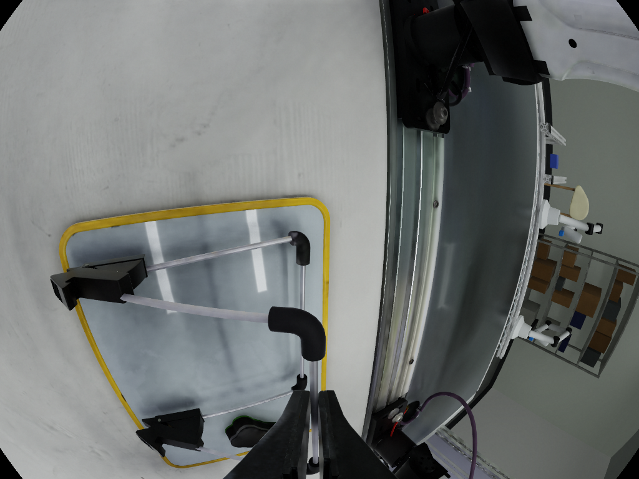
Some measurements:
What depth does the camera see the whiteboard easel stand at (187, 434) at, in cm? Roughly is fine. 15
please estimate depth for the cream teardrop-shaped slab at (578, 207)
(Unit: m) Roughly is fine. 1.10
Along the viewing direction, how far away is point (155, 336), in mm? 166
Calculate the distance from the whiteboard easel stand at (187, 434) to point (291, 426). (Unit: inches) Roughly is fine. 5
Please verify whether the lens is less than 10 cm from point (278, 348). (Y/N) N
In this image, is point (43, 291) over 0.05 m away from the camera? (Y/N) Y
